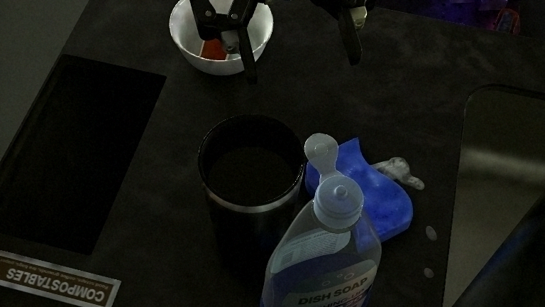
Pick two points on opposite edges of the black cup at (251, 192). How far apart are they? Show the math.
Real size: about 8.4 cm
Opposite edges: (206, 204), (301, 180)
Size in pixels = sqrt((301 - 206)^2 + (204 - 180)^2) = 98 px
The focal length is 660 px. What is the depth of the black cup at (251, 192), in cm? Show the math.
Distance = focal length * real size / size in pixels = 660 * 8.4 / 98 = 56.6 cm
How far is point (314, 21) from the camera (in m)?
0.825
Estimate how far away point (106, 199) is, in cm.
115.0
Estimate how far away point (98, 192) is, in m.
1.109
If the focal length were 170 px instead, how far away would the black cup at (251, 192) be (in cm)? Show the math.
Distance = focal length * real size / size in pixels = 170 * 8.4 / 98 = 14.6 cm
